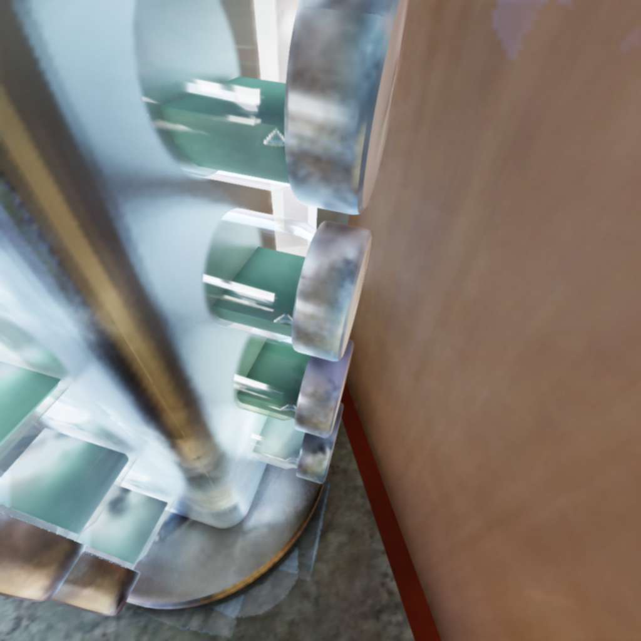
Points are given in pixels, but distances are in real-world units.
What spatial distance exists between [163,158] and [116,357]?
5.0 cm

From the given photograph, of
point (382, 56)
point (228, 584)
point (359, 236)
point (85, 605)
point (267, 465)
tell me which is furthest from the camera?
point (267, 465)

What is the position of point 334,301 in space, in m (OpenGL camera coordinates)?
(0.004, 0.005, -0.093)

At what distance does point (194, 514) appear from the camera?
189 millimetres

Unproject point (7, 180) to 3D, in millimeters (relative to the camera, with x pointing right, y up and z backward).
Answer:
(-50, 22, -53)

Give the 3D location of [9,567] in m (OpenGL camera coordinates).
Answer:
(-0.087, -0.069, -0.092)

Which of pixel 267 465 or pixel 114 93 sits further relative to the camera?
pixel 267 465

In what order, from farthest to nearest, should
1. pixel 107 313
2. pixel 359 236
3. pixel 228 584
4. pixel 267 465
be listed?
pixel 267 465, pixel 228 584, pixel 359 236, pixel 107 313

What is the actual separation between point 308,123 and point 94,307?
5.9 cm

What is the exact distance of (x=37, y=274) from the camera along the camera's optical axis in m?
0.065

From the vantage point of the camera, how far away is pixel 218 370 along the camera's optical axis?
0.124m

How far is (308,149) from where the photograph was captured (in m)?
0.063

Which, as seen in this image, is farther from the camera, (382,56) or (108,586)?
(108,586)

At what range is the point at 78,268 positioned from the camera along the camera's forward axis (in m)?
0.066

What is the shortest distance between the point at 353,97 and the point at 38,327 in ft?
0.284

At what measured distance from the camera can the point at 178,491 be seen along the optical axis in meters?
0.160

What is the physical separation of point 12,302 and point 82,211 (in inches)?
1.28

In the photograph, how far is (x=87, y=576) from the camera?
0.132 metres

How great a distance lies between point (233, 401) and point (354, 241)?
0.090 metres

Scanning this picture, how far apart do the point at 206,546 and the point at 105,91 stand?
0.723 ft

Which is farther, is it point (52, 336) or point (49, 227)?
point (52, 336)

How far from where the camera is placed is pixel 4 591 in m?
0.091

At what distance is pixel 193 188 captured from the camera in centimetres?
8.8
